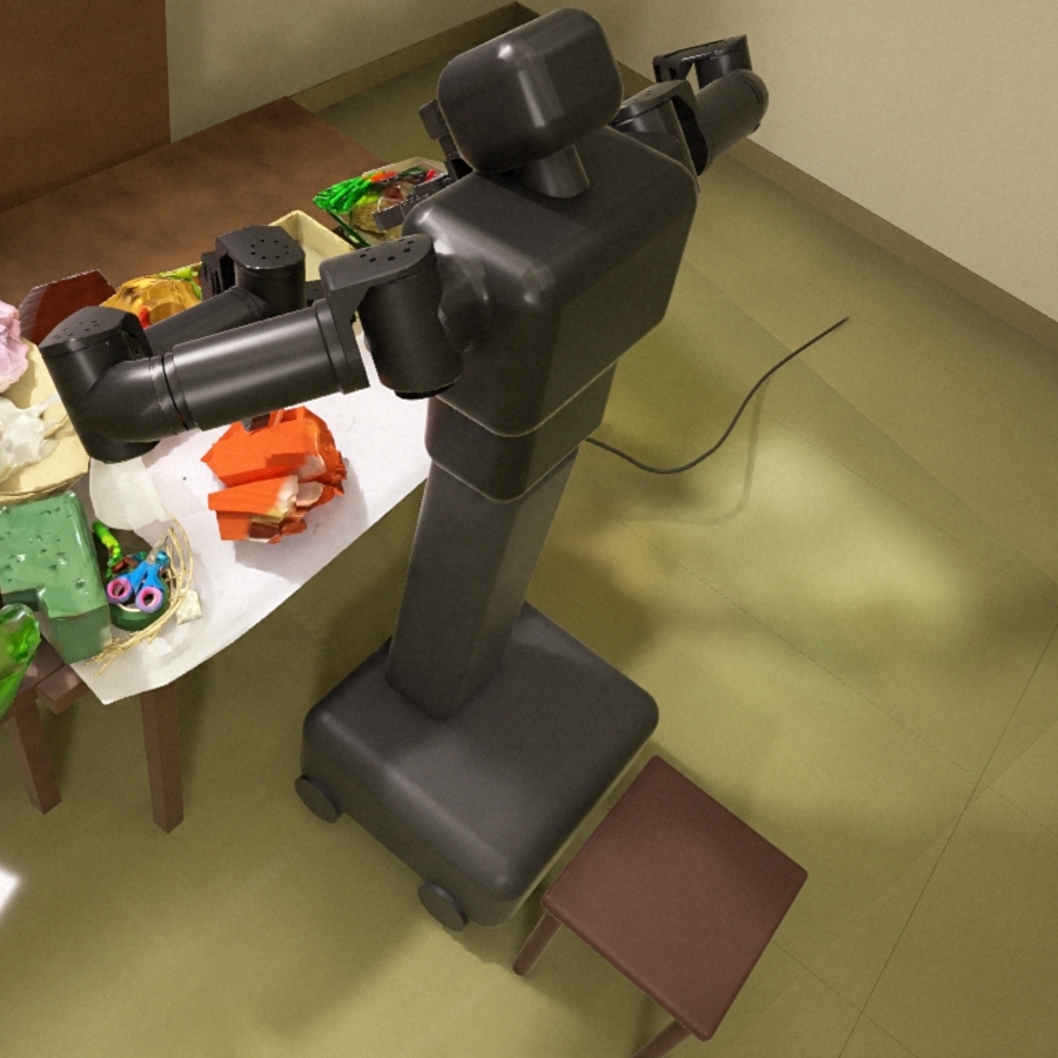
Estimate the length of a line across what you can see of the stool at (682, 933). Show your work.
Actual size ≈ 29.9 cm
Edge pixels: (574, 855), (746, 979)
Size in the image = sqrt((746 - 574)^2 + (979 - 855)^2) = 212 px
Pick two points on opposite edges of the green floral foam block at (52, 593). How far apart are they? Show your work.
Actual size ≈ 21.3 cm
Edge pixels: (30, 500), (70, 663)
Size in the image = sqrt((70 - 30)^2 + (663 - 500)^2) = 168 px
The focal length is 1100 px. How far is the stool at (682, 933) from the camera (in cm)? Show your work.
Depth = focal length * actual size / size in the image = 1100 * 29.9 / 212 = 155.1 cm
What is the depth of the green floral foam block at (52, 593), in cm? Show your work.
Depth = focal length * actual size / size in the image = 1100 * 21.3 / 168 = 139.5 cm
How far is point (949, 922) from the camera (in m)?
2.07
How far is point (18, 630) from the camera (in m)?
1.30
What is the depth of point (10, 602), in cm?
132.3
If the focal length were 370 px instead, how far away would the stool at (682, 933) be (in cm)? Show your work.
Depth = focal length * actual size / size in the image = 370 * 29.9 / 212 = 52.2 cm
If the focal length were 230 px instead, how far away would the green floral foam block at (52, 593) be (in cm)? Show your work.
Depth = focal length * actual size / size in the image = 230 * 21.3 / 168 = 29.2 cm
